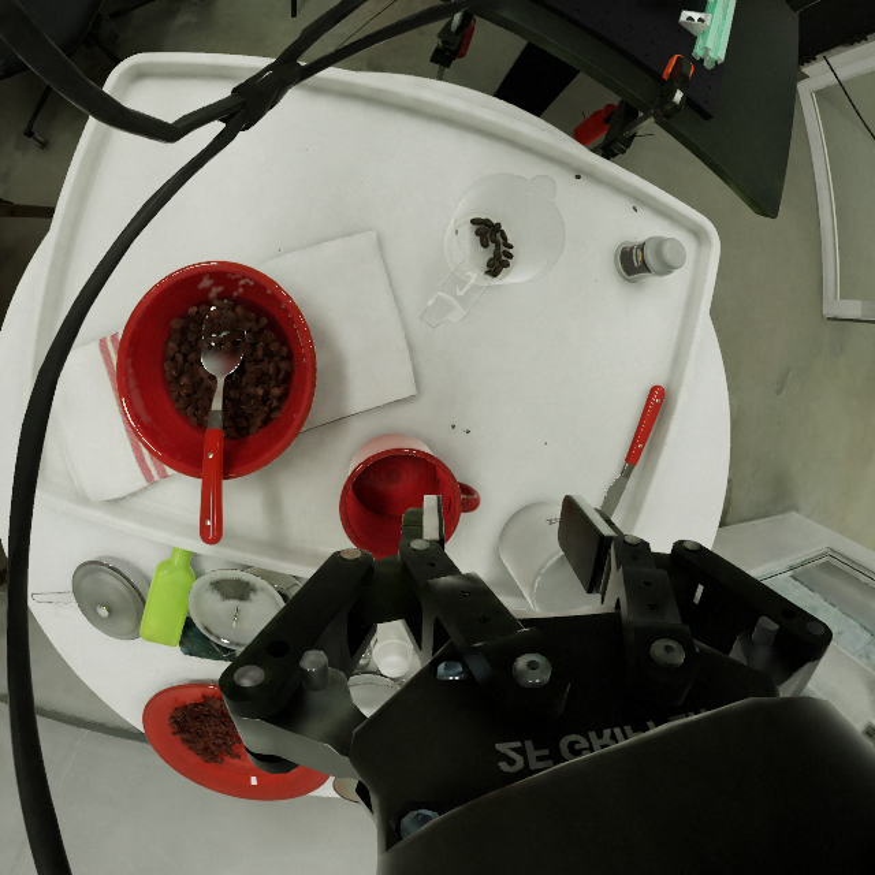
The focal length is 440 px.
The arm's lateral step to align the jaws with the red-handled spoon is 18.7 centimeters to the left.
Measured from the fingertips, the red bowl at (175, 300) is 29.2 centimeters away.
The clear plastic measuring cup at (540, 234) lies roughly 24.7 centimeters from the fingertips.
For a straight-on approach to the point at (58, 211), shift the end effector 36.3 centimeters to the left and 20.7 centimeters up.
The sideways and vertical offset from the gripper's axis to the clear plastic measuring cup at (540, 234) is 6.3 centimeters to the right and 14.7 centimeters up.
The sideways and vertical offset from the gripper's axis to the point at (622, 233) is 16.6 centimeters to the right and 17.3 centimeters up.
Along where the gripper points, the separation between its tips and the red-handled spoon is 13.6 centimeters.
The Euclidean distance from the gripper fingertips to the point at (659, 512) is 37.9 centimeters.
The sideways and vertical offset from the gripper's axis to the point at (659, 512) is 24.2 centimeters to the right and 12.7 centimeters down.
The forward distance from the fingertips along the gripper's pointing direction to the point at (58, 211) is 15.6 centimeters.
